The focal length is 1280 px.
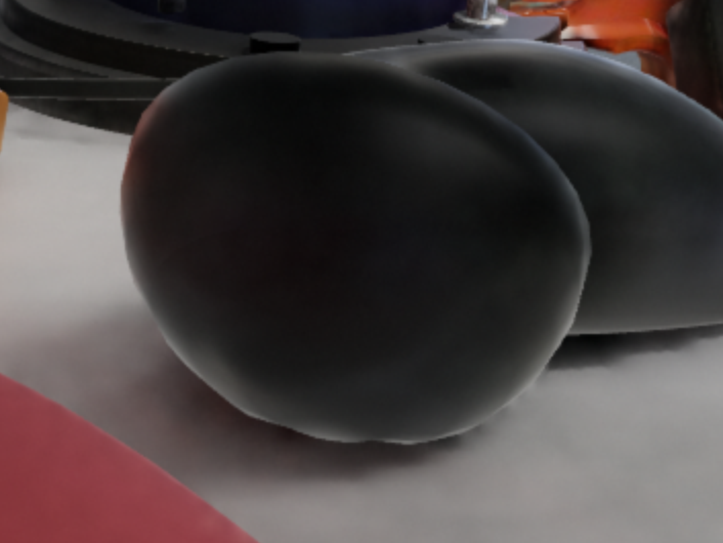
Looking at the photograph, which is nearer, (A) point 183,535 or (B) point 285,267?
(A) point 183,535

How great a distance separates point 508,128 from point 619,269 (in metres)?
0.035

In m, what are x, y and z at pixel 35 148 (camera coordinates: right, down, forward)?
(-0.066, -0.025, 0.267)

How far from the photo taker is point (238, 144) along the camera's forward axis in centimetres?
14.1

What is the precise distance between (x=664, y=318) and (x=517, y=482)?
46 mm

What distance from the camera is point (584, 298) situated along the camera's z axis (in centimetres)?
17.3

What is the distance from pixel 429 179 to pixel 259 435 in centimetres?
4.3

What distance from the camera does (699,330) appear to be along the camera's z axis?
201mm

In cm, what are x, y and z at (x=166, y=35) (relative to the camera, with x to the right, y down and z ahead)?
(-4.3, -5.2, 29.1)

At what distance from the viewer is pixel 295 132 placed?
0.456 feet

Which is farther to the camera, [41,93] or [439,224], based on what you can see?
[41,93]

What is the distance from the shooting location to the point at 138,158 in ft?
0.499

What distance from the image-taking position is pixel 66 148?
26.8 centimetres

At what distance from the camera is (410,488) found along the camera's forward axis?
0.151m

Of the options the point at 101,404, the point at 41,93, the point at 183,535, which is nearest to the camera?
the point at 183,535

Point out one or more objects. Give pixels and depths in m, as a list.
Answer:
- toy aubergine (463, 193): 0.139 m

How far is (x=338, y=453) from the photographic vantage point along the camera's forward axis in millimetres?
158

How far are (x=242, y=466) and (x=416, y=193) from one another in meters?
0.041
